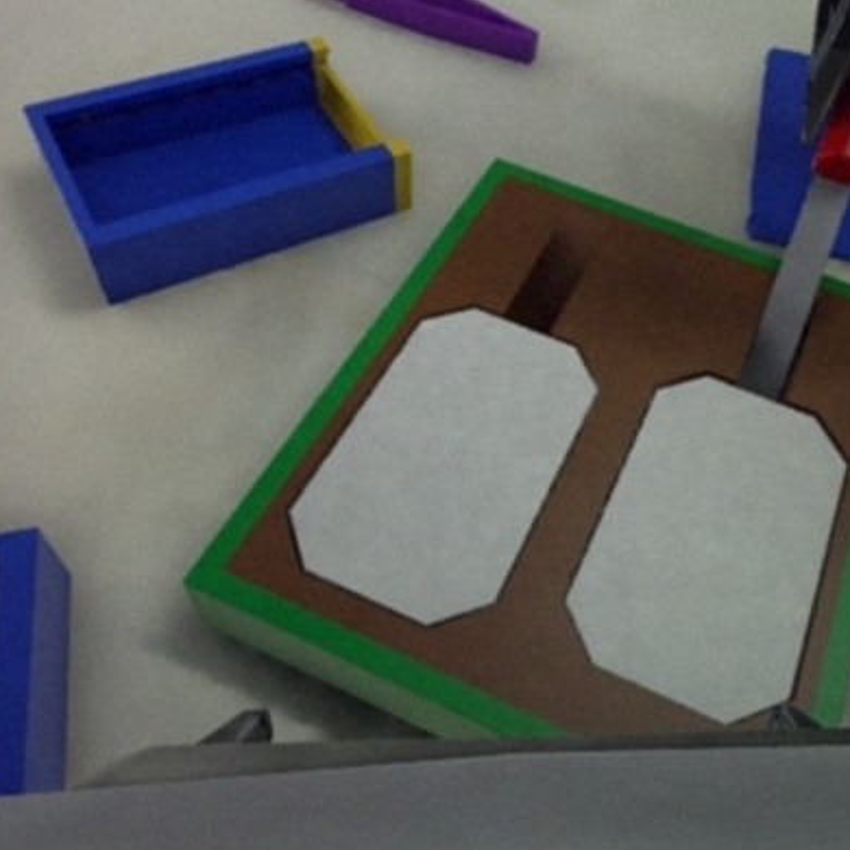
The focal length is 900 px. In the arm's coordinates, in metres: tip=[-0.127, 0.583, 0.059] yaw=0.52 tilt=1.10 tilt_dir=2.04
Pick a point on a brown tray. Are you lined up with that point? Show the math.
Brown tray: pixel (537, 670)
Going straight down, the gripper lands at: (492, 819)
Offset right in the picture ≈ 0.007 m
Offset up in the picture ≈ 0.025 m
Picture right, in the arm's axes = (cos(yaw), sin(yaw)) = (cos(0.52), sin(0.52)) = (0.868, 0.497)
Picture up, in the arm's axes = (-sin(yaw), cos(yaw)) = (-0.497, 0.868)
Move = offset right × picture right + offset up × picture up = 0.007 × (0.868, 0.497) + 0.025 × (-0.497, 0.868) = (-0.006, 0.025) m
Target = tip + move = (-0.127, 0.583) + (-0.006, 0.025) = (-0.133, 0.608) m
Distance to move = √((-0.006)² + 0.025²) = 0.026 m
Lined up (within 0.02 m)? 0.026 ≥ 0.02, so no
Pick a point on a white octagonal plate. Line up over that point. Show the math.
White octagonal plate: pixel (685, 552)
Going straight down, the gripper lands at: (492, 819)
Offset right in the picture ≈ 0.042 m
Offset up in the picture ≈ 0.054 m
Picture right, in the arm's axes = (cos(yaw), sin(yaw)) = (cos(0.52), sin(0.52)) = (0.868, 0.497)
Picture up, in the arm's axes = (-sin(yaw), cos(yaw)) = (-0.497, 0.868)
Move = offset right × picture right + offset up × picture up = 0.042 × (0.868, 0.497) + 0.054 × (-0.497, 0.868) = (0.010, 0.068) m
Target = tip + move = (-0.127, 0.583) + (0.010, 0.068) = (-0.117, 0.651) m
Distance to move = √(0.010² + 0.068²) = 0.069 m
Lined up before moving (within 0.02 m)? 0.069 ≥ 0.02, so no
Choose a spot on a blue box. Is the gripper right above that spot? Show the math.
Blue box: pixel (258, 123)
Going straight down, the gripper lands at: (492, 819)
Offset right in the picture ≈ -0.089 m
Offset up in the picture ≈ 0.224 m
Picture right, in the arm's axes = (cos(yaw), sin(yaw)) = (cos(0.52), sin(0.52)) = (0.868, 0.497)
Picture up, in the arm's axes = (-sin(yaw), cos(yaw)) = (-0.497, 0.868)
Move = offset right × picture right + offset up × picture up = -0.089 × (0.868, 0.497) + 0.224 × (-0.497, 0.868) = (-0.189, 0.150) m
Target = tip + move = (-0.127, 0.583) + (-0.189, 0.150) = (-0.316, 0.733) m
Distance to move = √((-0.189)² + 0.150²) = 0.241 m
Lined up (within 0.02 m)? 0.241 ≥ 0.02, so no
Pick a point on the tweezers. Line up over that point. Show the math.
Tweezers: pixel (502, 33)
Going straight down, the gripper lands at: (492, 819)
Offset right in the picture ≈ -0.005 m
Offset up in the picture ≈ 0.283 m
Picture right, in the arm's axes = (cos(yaw), sin(yaw)) = (cos(0.52), sin(0.52)) = (0.868, 0.497)
Picture up, in the arm's axes = (-sin(yaw), cos(yaw)) = (-0.497, 0.868)
Move = offset right × picture right + offset up × picture up = -0.005 × (0.868, 0.497) + 0.283 × (-0.497, 0.868) = (-0.145, 0.243) m
Target = tip + move = (-0.127, 0.583) + (-0.145, 0.243) = (-0.272, 0.826) m
Distance to move = √((-0.145)² + 0.243²) = 0.283 m
Lined up before moving (within 0.02 m)? 0.283 ≥ 0.02, so no
